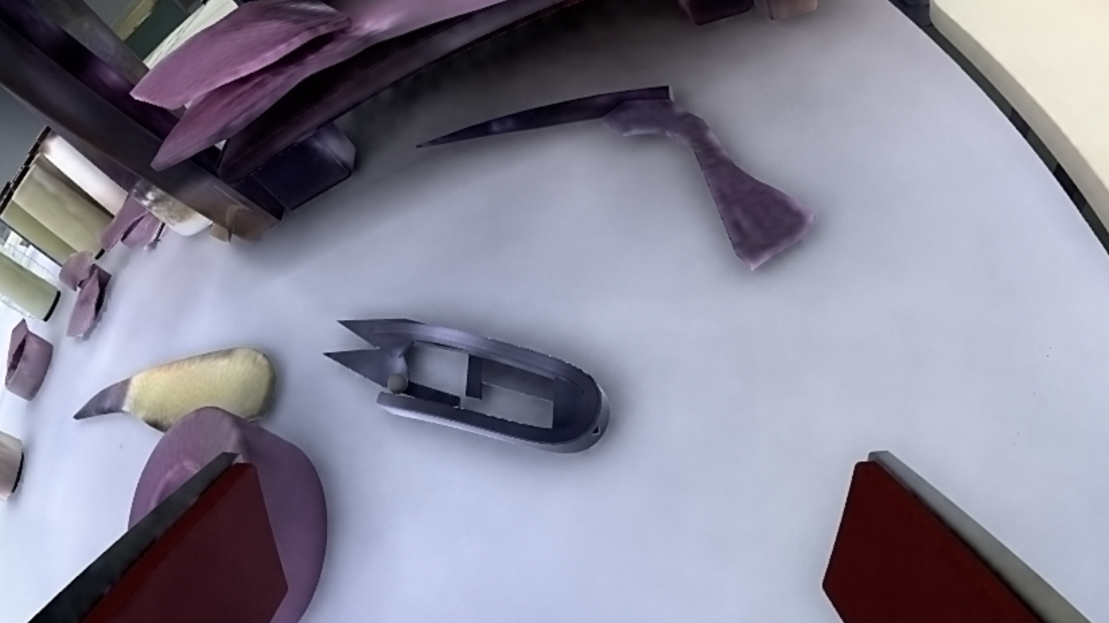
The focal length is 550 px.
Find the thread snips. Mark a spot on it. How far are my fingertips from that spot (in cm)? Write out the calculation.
Where the fingertips would meet: at (558, 544), depth ≈ 7.3 cm
Thread snips: at (525, 369), depth ≈ 15.5 cm
Forward = object depth - fingertip depth = 15.5 - 7.3 = 8.2 cm
Right of the fingertips ≈ -0.8 cm
Down from the fingertips ≈ -2.3 cm
Straight-line distance = √(forward² + right² + down²) = √(8.2² + (-0.8)² + (-2.3)²) = 8.6 cm
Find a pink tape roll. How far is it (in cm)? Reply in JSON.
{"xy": [34, 369], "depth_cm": 35.0}
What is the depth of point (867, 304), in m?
0.13
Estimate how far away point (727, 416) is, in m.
0.13
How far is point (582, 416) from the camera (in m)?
0.14
